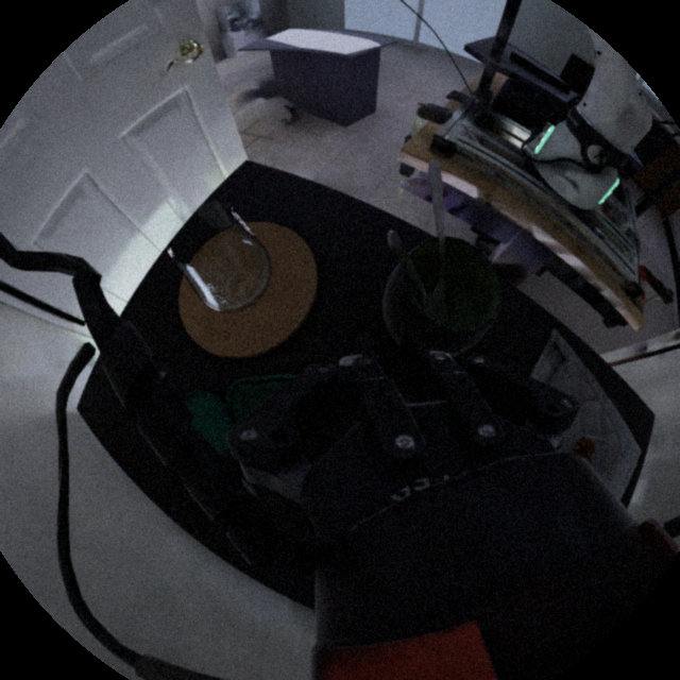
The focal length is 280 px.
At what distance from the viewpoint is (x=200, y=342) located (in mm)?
296

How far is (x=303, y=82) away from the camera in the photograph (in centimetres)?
119.3

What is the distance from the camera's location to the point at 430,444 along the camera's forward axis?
2.98 inches

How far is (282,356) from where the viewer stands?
0.988ft

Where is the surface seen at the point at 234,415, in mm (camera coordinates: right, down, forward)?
(-115, 83, 278)

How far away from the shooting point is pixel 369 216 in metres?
0.344

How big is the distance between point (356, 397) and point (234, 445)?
62 millimetres

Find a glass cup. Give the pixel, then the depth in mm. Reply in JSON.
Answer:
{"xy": [205, 256], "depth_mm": 281}

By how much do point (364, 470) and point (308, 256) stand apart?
288 millimetres

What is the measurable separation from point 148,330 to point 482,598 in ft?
1.330

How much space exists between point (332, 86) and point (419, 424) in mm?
1838

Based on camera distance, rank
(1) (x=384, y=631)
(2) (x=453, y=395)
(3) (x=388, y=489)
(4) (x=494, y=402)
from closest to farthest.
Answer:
(1) (x=384, y=631)
(3) (x=388, y=489)
(2) (x=453, y=395)
(4) (x=494, y=402)

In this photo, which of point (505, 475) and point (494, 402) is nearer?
point (505, 475)

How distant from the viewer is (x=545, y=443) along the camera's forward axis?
6.8 centimetres

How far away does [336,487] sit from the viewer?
2.50 inches

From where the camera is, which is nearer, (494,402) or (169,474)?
(494,402)

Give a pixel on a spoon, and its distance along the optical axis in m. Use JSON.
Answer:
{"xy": [406, 265], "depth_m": 0.187}

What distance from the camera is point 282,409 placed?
9.2 centimetres

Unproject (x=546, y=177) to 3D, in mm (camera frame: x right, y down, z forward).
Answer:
(350, -274, 316)

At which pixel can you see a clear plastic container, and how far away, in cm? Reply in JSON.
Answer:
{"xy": [601, 441], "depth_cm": 23.1}
